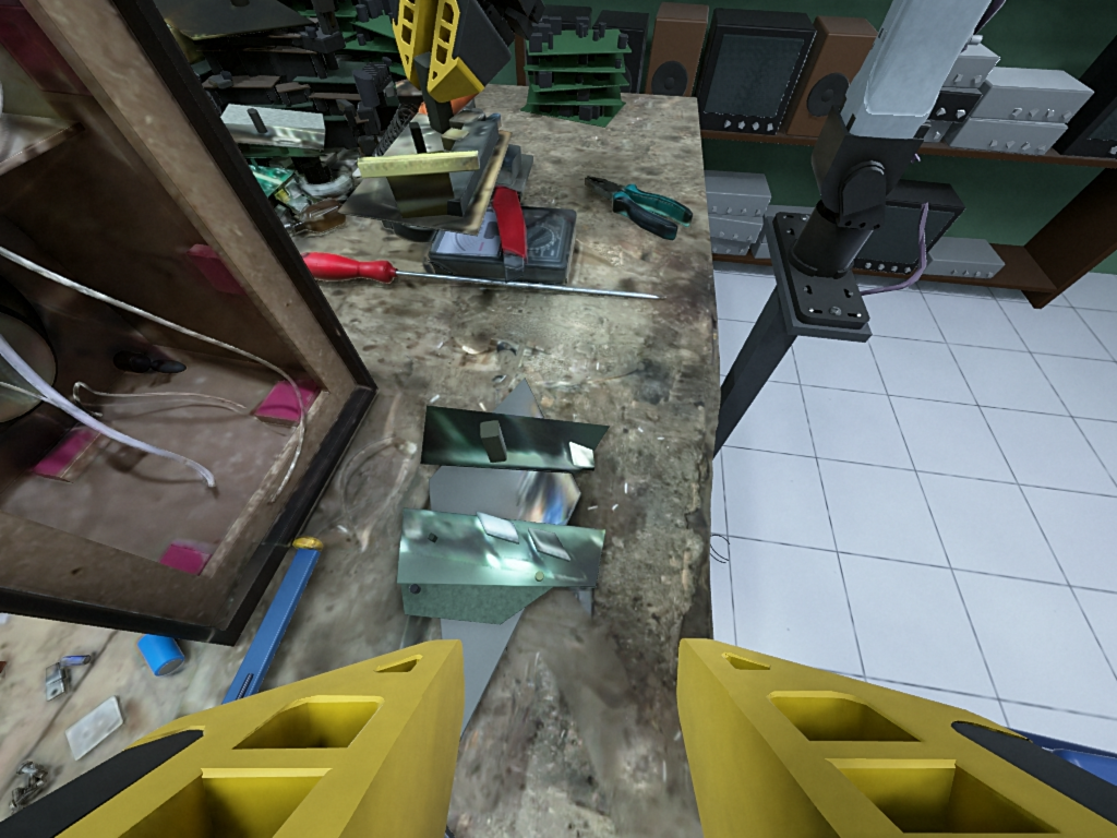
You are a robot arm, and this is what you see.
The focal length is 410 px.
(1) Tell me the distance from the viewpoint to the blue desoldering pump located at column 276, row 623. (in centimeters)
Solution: 26 centimeters
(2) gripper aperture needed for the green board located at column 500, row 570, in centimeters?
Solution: 7 centimeters
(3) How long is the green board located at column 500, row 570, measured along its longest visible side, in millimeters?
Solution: 139 millimeters
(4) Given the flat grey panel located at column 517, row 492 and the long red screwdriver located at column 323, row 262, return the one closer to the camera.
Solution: The flat grey panel
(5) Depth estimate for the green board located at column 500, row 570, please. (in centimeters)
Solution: 29 centimeters
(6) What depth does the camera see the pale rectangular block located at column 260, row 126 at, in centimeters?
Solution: 47 centimeters
